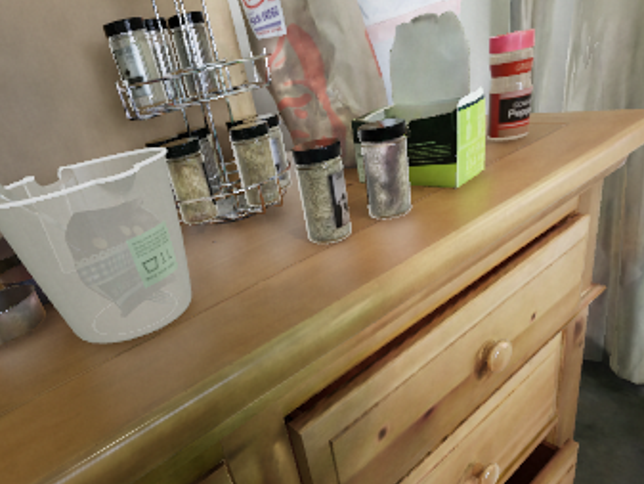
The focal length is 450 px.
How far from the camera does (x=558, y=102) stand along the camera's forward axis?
120.1cm

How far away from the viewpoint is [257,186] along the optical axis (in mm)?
504

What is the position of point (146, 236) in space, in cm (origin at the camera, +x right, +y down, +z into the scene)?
(-12.3, -0.2, 29.6)

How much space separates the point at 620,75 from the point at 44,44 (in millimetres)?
1128

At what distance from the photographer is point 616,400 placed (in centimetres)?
132.3

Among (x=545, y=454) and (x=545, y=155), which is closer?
(x=545, y=155)

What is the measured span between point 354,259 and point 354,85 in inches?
13.06

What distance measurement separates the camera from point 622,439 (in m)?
1.202

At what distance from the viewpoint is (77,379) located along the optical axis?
0.282m

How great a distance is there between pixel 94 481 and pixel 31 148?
435 millimetres

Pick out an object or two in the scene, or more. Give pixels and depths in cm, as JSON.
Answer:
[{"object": "wire spice rack", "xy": [226, 211], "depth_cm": 56.1}, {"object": "translucent measuring jug", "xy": [111, 249], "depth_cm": 28.1}, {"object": "pepper bottle", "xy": [516, 67], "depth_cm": 62.2}]

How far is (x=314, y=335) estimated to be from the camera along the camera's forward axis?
30.9 centimetres

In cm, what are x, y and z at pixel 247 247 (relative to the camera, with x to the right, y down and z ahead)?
(-8.1, 0.9, 45.6)

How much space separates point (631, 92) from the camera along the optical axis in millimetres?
1075

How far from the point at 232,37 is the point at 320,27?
14.9cm

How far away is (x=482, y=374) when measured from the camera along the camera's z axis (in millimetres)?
542
